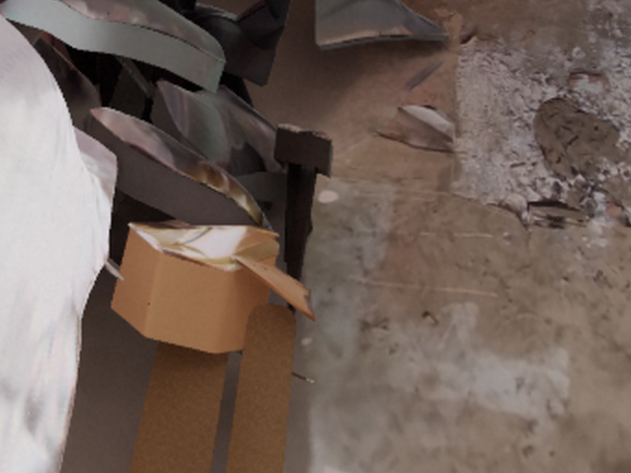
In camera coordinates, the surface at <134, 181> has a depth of 1.63 m.
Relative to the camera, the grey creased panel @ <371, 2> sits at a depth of 2.06 m.
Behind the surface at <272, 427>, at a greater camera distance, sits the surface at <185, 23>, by 0.27 m.
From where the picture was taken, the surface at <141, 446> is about 1.57 m away.
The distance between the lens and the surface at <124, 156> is 1.63 m.
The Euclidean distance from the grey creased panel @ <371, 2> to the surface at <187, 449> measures 0.86 m.
